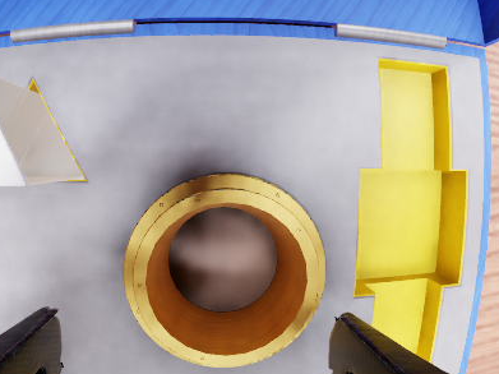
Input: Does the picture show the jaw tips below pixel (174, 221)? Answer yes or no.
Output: Yes
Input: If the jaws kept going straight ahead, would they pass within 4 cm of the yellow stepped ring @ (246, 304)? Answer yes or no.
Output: Yes
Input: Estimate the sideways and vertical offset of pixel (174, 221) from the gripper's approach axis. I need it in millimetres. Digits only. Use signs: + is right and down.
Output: -5, -20
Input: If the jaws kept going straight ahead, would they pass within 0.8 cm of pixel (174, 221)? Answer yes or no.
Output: No
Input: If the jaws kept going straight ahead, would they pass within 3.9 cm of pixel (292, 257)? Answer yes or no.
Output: Yes
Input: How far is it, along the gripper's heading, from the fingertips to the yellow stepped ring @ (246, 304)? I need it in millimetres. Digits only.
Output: 32
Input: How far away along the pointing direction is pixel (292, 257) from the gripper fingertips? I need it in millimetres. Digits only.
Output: 25
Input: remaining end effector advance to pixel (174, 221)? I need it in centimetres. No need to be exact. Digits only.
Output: 2
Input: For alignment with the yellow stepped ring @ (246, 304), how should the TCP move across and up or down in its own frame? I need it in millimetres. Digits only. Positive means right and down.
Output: 17, 19
